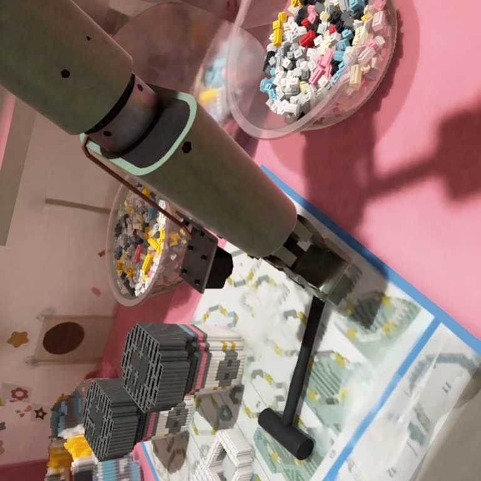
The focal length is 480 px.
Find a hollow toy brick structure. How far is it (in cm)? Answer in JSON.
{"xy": [164, 362], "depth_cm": 38.9}
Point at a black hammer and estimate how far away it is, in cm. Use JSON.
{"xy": [291, 438], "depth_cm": 37.7}
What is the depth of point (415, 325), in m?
0.322
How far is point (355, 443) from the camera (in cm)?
34.9
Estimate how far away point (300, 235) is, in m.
0.277
